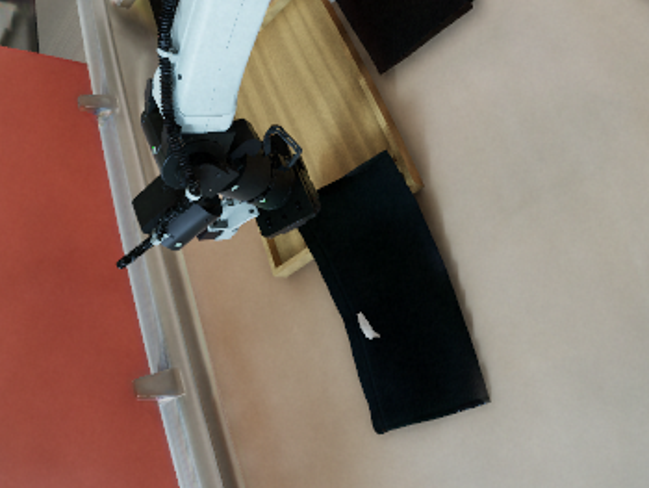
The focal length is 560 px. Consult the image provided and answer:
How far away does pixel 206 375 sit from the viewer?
90.8 centimetres

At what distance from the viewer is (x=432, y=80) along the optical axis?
0.667 m

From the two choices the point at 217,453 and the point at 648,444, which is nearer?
the point at 648,444

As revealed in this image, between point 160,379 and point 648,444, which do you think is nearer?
point 648,444

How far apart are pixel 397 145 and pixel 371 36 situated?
16.0 cm

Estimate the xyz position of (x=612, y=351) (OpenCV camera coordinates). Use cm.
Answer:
(29.1, 9.7, 50.6)

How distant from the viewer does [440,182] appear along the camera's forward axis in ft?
2.142

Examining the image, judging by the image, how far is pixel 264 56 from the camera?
2.804 ft

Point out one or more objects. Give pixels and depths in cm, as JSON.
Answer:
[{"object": "wooden tray wall", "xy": [377, 102], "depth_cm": 69.3}]

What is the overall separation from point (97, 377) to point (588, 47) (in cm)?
80.7

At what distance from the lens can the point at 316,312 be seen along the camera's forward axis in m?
0.759

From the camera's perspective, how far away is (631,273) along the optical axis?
502mm

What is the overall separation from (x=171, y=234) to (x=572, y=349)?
16.46 inches

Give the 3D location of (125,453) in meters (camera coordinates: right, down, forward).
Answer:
(-0.299, 0.317, 0.770)

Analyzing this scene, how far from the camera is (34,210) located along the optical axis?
86.2 cm

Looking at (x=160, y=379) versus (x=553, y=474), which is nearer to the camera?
(x=553, y=474)

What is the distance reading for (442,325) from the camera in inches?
24.56

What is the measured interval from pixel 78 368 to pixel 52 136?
46.3 cm
